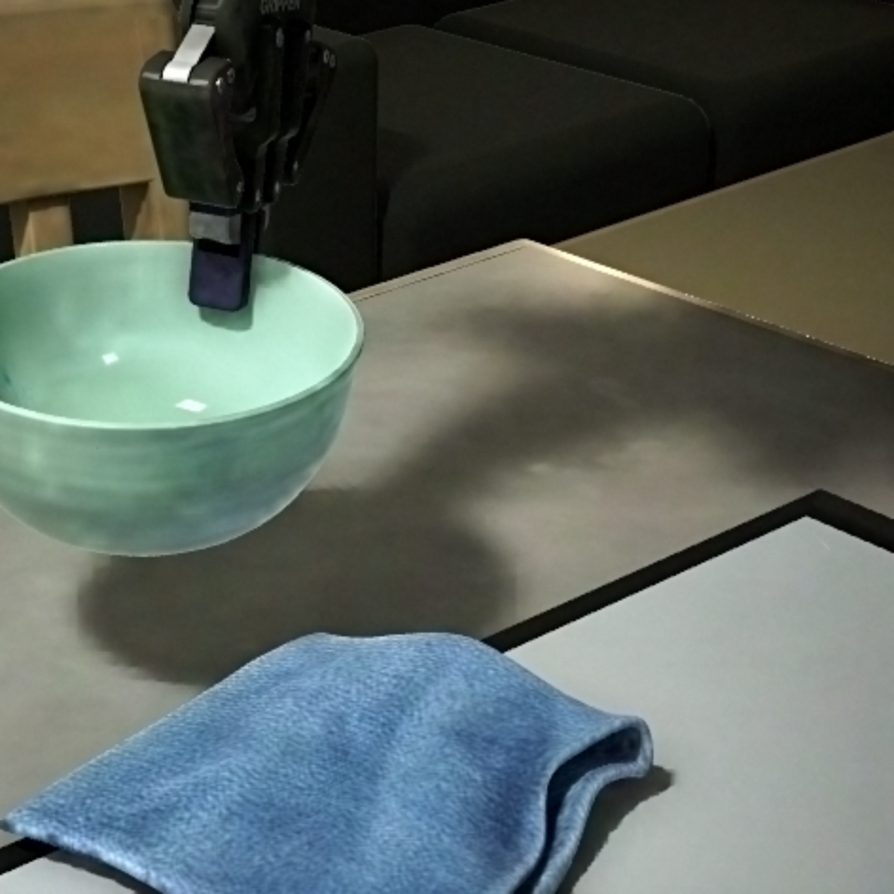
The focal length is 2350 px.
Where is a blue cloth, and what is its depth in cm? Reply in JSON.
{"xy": [353, 758], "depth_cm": 72.1}
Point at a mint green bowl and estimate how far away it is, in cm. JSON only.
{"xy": [165, 463], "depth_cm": 74.6}
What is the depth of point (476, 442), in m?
1.025
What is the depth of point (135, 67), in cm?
121.6
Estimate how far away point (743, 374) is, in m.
1.098
